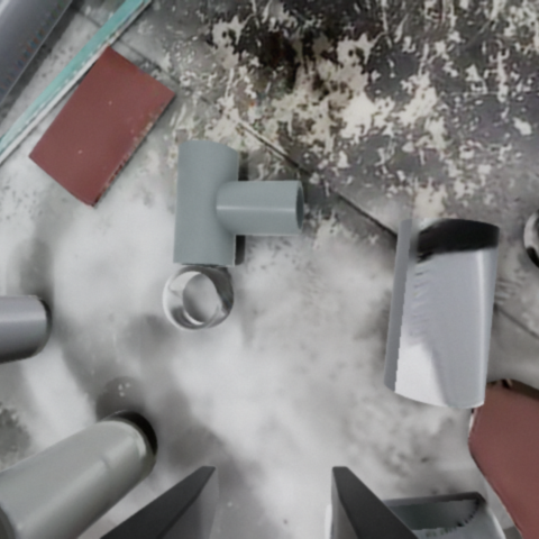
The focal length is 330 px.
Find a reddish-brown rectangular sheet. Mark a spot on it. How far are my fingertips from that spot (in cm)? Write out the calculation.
Where the fingertips would meet: at (274, 477), depth ≈ 8.6 cm
Reddish-brown rectangular sheet: at (94, 140), depth ≈ 16.2 cm
Forward = object depth - fingertip depth = 16.2 - 8.6 = 7.6 cm
Right of the fingertips ≈ -9.6 cm
Down from the fingertips ≈ -11.9 cm
Straight-line distance = sqrt(forward^2 + right^2 + down^2) = sqrt(7.6^2 + (-9.6)^2 + (-11.9)^2) = 17.1 cm
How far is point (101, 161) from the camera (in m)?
0.160
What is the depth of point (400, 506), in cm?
11.7
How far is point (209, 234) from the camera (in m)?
0.126
